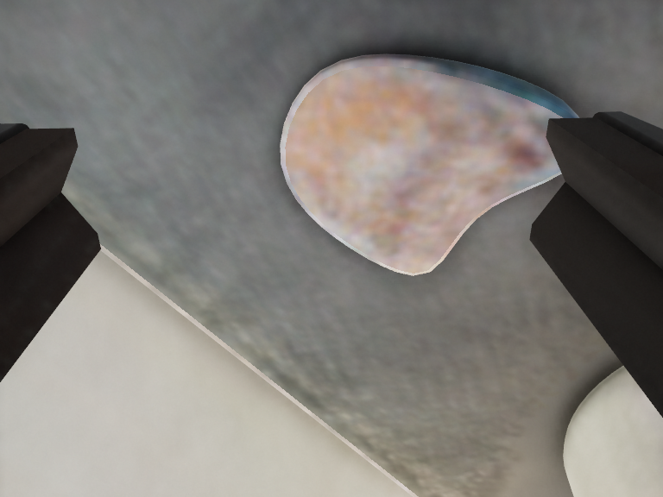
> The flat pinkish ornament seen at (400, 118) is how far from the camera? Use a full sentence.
In camera coordinates, the flat pinkish ornament seen at (400, 118) has a depth of 0.123 m.
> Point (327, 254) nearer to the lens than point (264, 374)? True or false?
true
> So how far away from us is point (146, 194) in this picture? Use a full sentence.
In this image, the depth of point (146, 194) is roughly 0.149 m.
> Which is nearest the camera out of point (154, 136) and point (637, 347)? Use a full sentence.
In the comparison between point (154, 136) and point (637, 347), the closer to the camera is point (637, 347).
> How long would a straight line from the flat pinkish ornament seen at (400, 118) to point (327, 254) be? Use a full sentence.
Measured point to point, the flat pinkish ornament seen at (400, 118) and point (327, 254) are 0.046 m apart.
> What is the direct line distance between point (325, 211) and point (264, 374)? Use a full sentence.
The distance separating point (325, 211) and point (264, 374) is roughly 0.075 m.
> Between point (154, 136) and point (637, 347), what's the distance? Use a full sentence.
The distance separating point (154, 136) and point (637, 347) is roughly 0.113 m.
